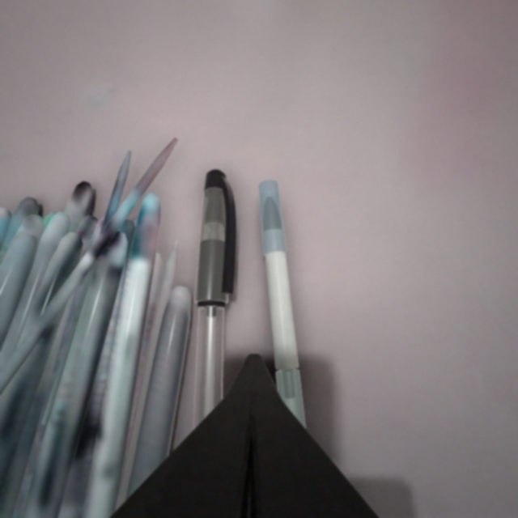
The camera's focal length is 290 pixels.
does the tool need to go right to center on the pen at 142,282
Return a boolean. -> False
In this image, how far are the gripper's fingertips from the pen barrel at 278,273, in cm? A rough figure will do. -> It's 4cm.
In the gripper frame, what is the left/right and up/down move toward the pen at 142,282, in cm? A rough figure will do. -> Go 4cm left and 3cm up.
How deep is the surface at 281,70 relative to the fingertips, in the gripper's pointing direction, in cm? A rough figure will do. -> I'd say 11cm.
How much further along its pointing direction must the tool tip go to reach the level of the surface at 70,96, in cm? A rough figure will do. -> Estimated 9cm.
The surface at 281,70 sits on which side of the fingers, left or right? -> The surface at 281,70? right.
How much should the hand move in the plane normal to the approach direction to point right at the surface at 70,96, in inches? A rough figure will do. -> It's 4in left and 4in up.
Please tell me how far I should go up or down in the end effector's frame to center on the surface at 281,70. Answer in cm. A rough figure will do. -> You'd move 11cm up.
